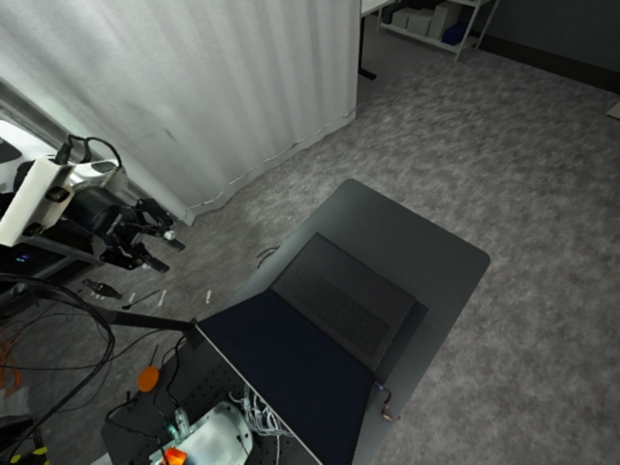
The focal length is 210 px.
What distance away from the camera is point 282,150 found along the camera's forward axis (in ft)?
6.982

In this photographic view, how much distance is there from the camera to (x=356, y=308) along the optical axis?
0.566 metres

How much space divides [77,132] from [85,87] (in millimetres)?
236

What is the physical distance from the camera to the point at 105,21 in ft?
3.248

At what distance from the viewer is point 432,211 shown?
178.0cm

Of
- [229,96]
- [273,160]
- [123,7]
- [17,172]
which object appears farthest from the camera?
[273,160]

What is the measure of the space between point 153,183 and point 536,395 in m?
2.772

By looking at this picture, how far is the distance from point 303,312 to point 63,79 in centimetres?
159.5

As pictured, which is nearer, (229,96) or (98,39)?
(98,39)

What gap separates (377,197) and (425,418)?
1.280 meters

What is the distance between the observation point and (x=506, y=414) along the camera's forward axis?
1154 millimetres

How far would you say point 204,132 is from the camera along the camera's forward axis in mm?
1580

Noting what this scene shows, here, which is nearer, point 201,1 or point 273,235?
point 201,1

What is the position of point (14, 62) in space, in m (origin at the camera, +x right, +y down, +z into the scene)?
(-1.286, -0.739, 0.921)

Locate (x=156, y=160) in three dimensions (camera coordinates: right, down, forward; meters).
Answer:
(-1.088, -0.511, 1.503)

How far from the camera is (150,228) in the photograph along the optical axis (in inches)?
14.78

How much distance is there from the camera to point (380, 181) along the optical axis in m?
1.992
